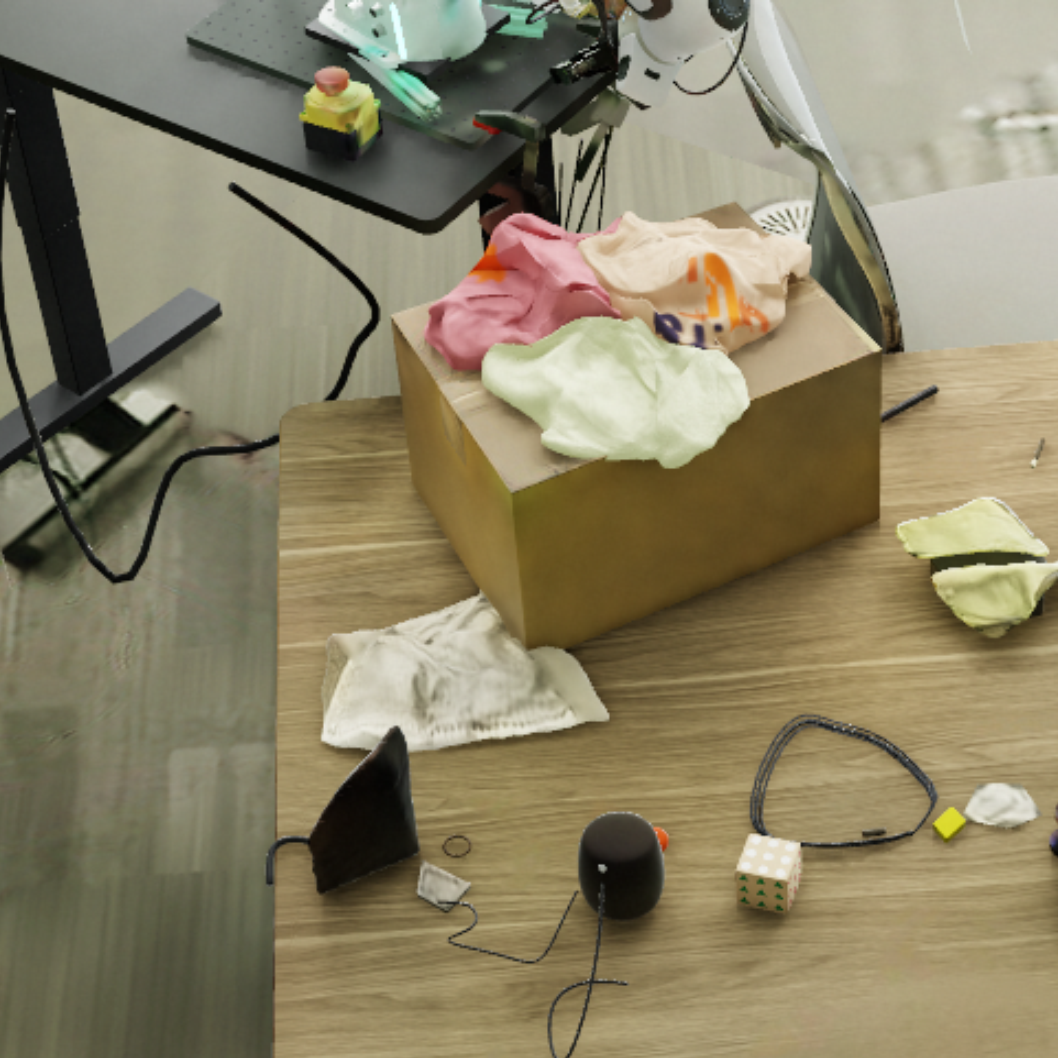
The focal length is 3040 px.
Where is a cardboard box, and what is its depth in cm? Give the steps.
Pixel: (671, 531)
Endpoints: (411, 480), (879, 445)
Size in the image = √((879 - 411)² + (480 - 445)²) = 469 px
Real size ≈ 56.7 cm
Depth = focal length · real size / size in the image = 3040 · 56.7 / 469 = 367.5 cm
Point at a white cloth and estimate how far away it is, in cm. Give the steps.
Pixel: (449, 691)
Endpoints: (321, 692), (569, 653)
Size in the image = √((569 - 321)² + (692 - 653)²) = 251 px
Real size ≈ 28.5 cm
Depth = focal length · real size / size in the image = 3040 · 28.5 / 251 = 345.2 cm
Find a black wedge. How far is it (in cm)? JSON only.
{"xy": [379, 808], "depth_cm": 319.0}
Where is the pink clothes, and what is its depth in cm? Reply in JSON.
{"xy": [548, 287], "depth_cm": 346.1}
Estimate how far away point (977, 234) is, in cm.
424.7
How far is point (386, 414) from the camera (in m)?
3.824
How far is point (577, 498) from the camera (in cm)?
336.4
